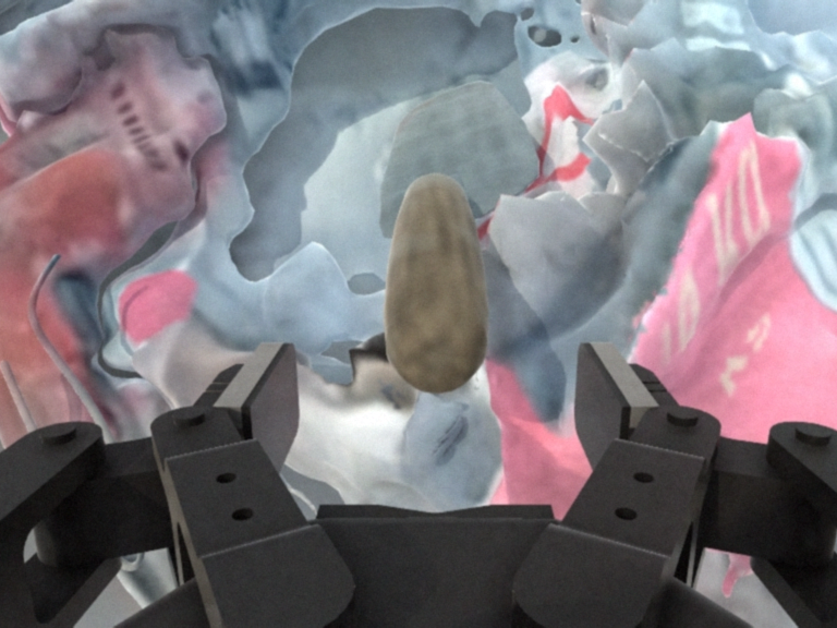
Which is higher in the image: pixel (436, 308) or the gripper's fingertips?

Pixel (436, 308).

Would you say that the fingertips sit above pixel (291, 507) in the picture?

Yes.

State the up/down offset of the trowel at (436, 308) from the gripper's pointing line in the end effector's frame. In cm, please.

Up 0.8 centimetres.

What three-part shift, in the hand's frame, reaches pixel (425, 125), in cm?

Left 0.8 centimetres, up 4.7 centimetres, forward 28.0 centimetres.

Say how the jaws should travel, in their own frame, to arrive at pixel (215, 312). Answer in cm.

Left 11.9 centimetres, down 4.7 centimetres, forward 21.0 centimetres.

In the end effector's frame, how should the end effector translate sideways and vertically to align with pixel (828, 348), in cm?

Right 15.6 centimetres, down 3.3 centimetres.

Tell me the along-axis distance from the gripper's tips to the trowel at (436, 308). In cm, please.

3.3 centimetres.

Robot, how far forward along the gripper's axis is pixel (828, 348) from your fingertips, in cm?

11.6 centimetres.

